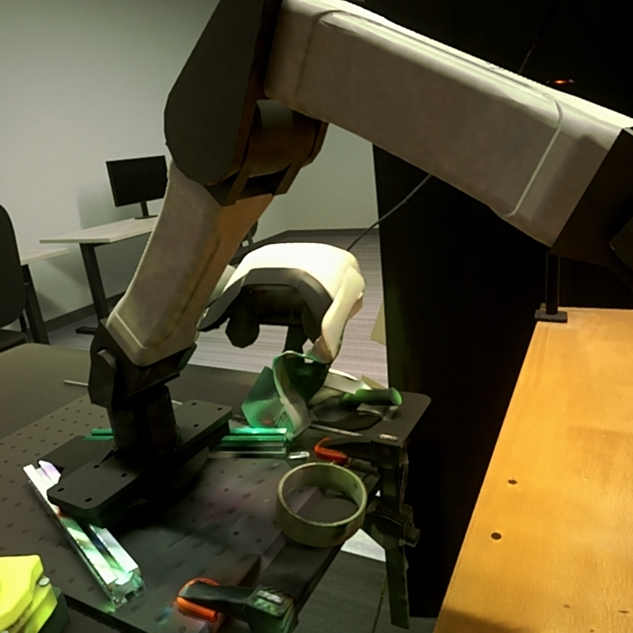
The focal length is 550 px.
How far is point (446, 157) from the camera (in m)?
0.27
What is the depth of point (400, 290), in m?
1.13
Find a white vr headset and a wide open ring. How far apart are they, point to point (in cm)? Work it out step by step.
White vr headset: at (259, 282), depth ≈ 64.8 cm
Wide open ring: at (308, 534), depth ≈ 49.0 cm
Offset in the image plane ≈ 24.3 cm
Depth offset = 64.8 - 49.0 = 15.8 cm
Straight-line distance = √(offset in the image plane² + depth offset²) = √(24.3² + 15.8²) = 29.0 cm
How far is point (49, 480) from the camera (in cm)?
59.5
